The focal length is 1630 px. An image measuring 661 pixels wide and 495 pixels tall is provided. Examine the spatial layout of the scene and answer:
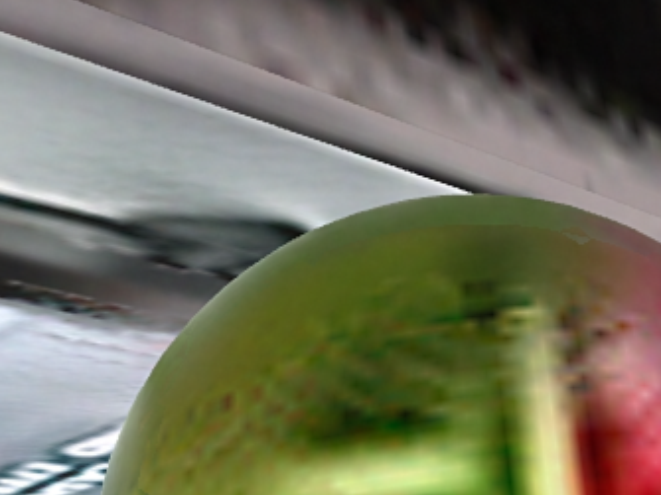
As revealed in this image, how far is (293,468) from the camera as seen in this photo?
84 millimetres

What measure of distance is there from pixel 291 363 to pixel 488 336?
11 mm

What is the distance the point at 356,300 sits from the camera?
89mm

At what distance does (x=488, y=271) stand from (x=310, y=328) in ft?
0.033

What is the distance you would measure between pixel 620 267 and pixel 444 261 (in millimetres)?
10

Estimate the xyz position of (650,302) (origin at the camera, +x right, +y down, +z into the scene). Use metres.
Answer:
(0.018, 0.003, 0.089)

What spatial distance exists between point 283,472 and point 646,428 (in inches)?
0.74

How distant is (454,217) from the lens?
3.72 inches

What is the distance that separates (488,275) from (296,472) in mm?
15

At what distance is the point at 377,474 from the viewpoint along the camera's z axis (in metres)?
0.082

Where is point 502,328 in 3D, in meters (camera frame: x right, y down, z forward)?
(0.009, 0.004, 0.086)

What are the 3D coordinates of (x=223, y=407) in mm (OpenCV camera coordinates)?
(-6, 9, 88)

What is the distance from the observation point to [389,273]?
9.0 centimetres

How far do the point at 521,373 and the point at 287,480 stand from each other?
0.043ft

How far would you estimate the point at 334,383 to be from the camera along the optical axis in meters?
0.085

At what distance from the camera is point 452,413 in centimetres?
8.3

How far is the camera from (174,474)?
8.9cm

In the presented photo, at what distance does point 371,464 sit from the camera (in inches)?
3.24
